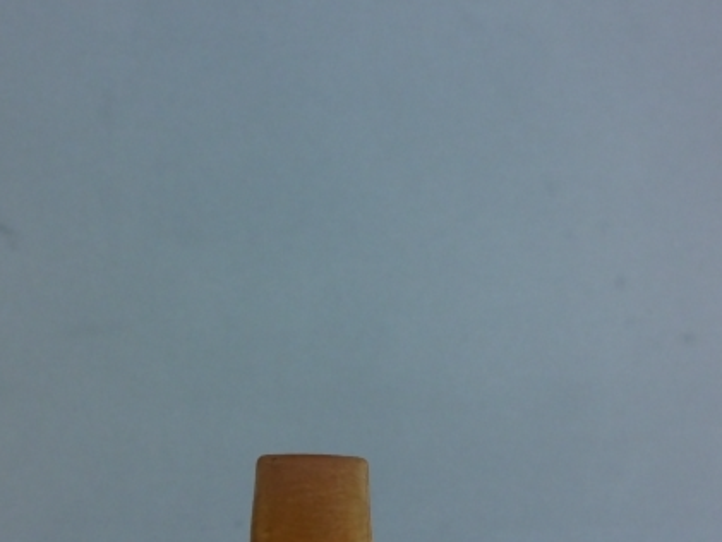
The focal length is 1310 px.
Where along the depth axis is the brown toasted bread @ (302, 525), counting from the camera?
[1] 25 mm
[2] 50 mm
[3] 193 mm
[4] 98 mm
3

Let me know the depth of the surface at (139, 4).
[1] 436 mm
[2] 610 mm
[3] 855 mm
1

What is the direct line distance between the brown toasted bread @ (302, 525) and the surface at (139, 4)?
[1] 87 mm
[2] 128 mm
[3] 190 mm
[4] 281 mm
4

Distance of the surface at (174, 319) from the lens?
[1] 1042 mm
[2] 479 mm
2

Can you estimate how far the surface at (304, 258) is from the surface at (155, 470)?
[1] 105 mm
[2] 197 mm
1

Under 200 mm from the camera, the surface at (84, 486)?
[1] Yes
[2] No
2

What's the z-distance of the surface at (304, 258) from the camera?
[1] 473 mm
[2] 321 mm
1

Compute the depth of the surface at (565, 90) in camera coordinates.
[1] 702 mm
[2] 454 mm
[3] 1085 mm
2

